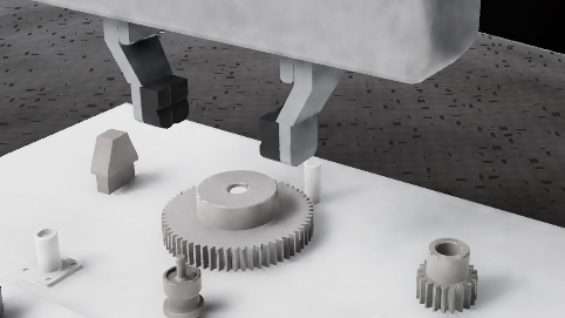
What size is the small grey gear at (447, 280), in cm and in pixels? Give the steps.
Physical span ≈ 2.6 cm
Opposite edges: (447, 238), (447, 309)
Apparent span = 309 - 238 = 71 px
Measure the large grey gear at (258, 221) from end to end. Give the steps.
Physical span ≈ 6.1 cm
Opposite edges: (161, 221), (312, 221)
Apparent span = 312 - 161 = 151 px
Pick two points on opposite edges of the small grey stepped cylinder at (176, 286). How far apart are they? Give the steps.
Physical span ≈ 1.3 cm
Opposite edges: (163, 286), (201, 286)
Apparent span = 201 - 163 = 38 px
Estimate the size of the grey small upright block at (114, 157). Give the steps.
Physical span ≈ 2.9 cm
Opposite edges: (110, 194), (118, 130)
Apparent span = √((118 - 110)² + (194 - 130)²) = 64 px
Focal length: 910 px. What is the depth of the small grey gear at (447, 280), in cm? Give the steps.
Distance from the camera = focal length · physical span / apparent span = 910 · 2.6 / 71 = 33.3 cm
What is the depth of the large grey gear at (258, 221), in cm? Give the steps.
Distance from the camera = focal length · physical span / apparent span = 910 · 6.1 / 151 = 36.8 cm
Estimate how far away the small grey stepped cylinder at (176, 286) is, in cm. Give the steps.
Distance from the camera = focal length · physical span / apparent span = 910 · 1.3 / 38 = 31.1 cm
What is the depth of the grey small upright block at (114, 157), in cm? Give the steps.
Distance from the camera = focal length · physical span / apparent span = 910 · 2.9 / 64 = 41.2 cm
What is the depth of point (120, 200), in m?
0.41
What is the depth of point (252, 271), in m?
0.35
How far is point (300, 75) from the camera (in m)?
0.32
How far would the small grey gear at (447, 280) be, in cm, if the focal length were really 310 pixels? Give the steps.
Distance from the camera = focal length · physical span / apparent span = 310 · 2.6 / 71 = 11.4 cm
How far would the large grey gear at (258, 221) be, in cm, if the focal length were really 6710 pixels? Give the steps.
Distance from the camera = focal length · physical span / apparent span = 6710 · 6.1 / 151 = 271.1 cm
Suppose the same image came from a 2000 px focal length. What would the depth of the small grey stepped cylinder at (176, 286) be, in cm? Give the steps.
Distance from the camera = focal length · physical span / apparent span = 2000 · 1.3 / 38 = 68.4 cm
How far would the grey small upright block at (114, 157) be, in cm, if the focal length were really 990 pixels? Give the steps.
Distance from the camera = focal length · physical span / apparent span = 990 · 2.9 / 64 = 44.9 cm
